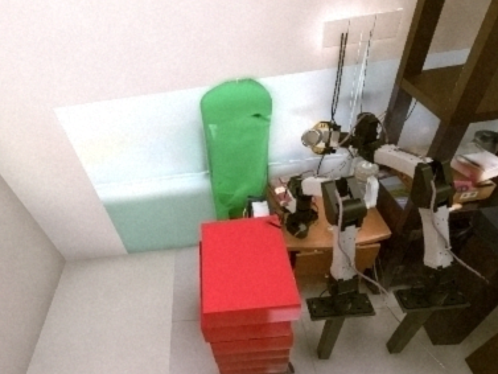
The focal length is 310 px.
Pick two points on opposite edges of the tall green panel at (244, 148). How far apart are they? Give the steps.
Actual size: about 27.0 cm
Edge pixels: (207, 153), (268, 145)
Size in pixels = sqrt((268 - 207)^2 + (153 - 145)^2) = 62 px
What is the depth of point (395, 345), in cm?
127.5
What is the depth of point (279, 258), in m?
0.92
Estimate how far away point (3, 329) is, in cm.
136.8
